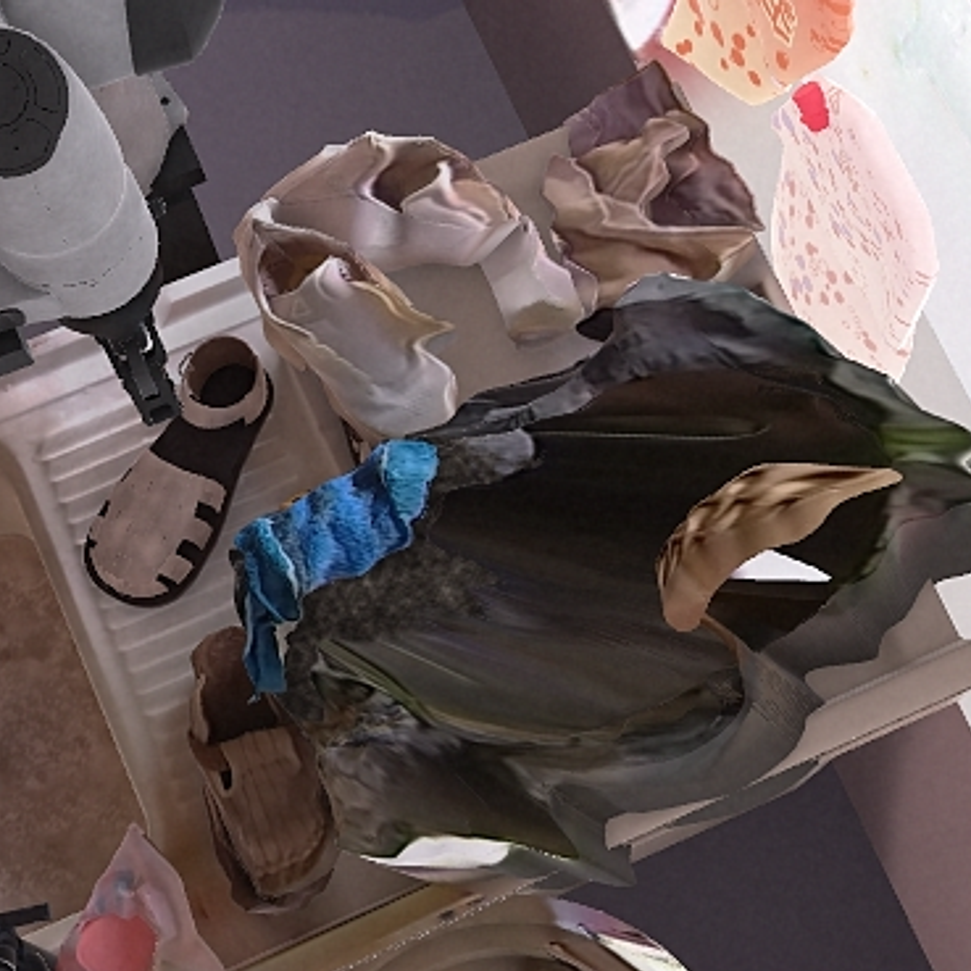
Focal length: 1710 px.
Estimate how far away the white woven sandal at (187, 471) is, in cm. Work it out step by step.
True size ≈ 23.8 cm
Edges: (118, 599), (254, 351)
Size in the image = √((254 - 118)² + (599 - 351)²) = 283 px
Depth = focal length × true size / size in the image = 1710 × 23.8 / 283 = 143.8 cm
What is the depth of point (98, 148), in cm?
86.0
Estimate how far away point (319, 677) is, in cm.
121.2
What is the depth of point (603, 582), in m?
1.24
